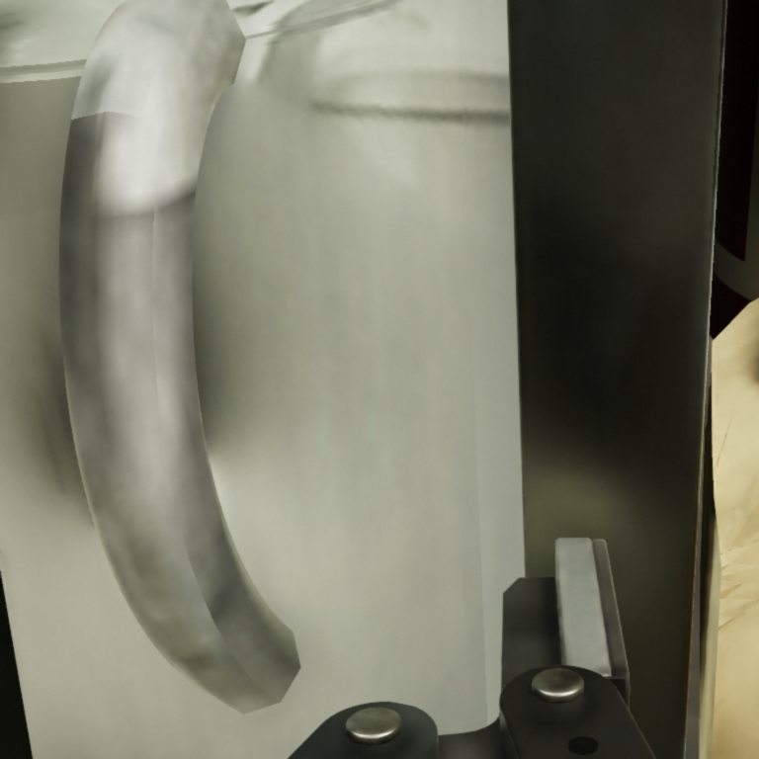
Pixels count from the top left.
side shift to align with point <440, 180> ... 1.8 inches left
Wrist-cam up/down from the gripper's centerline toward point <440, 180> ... Up
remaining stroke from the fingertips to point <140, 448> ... 1.2 inches
